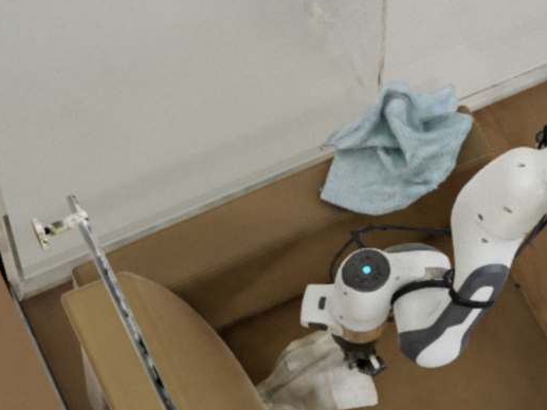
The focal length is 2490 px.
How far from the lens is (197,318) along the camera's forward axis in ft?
12.825

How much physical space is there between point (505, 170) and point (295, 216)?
0.613m

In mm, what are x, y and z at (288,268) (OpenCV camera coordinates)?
(24, 104, 4051)

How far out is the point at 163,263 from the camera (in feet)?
12.846

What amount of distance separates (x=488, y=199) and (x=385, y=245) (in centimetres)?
73.4

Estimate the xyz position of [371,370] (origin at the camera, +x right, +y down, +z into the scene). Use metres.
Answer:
(0.152, 0.256, 3.843)

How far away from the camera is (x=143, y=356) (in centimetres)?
340.3

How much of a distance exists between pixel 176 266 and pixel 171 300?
0.084 metres

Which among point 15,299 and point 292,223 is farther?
point 15,299

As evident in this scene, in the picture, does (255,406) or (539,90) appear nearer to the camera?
(255,406)

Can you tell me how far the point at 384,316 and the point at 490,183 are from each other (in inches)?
15.01

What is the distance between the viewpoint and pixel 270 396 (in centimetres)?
404.4

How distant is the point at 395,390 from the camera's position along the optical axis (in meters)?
4.056

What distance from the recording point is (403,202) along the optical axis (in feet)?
12.906

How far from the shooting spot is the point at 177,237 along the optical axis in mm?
3934

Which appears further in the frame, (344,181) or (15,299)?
(15,299)

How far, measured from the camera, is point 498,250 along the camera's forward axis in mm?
3494

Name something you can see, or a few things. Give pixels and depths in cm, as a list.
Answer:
- light blue cloth (383, 173): 395.9 cm
